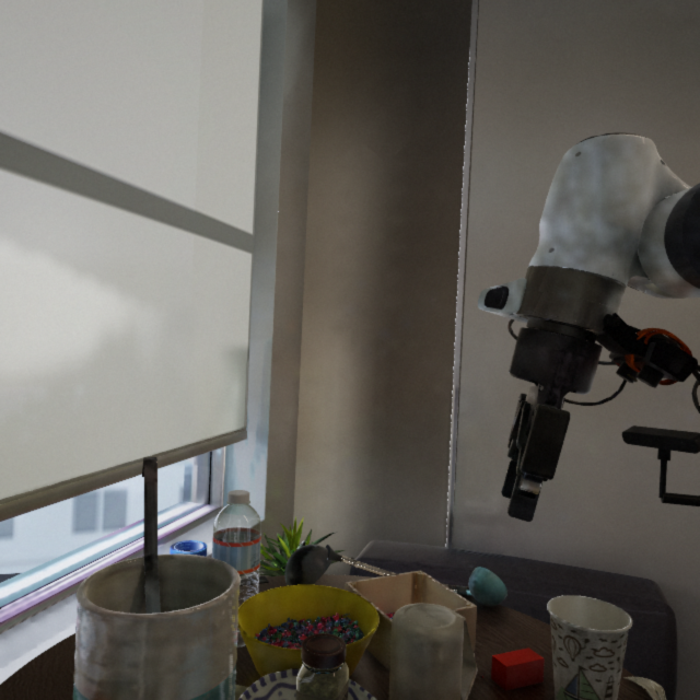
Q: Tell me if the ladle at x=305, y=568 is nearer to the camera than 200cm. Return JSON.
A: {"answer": true}
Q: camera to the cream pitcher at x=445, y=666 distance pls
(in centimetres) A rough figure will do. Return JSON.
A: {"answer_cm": 62}
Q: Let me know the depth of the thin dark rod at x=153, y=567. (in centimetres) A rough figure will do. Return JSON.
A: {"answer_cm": 55}
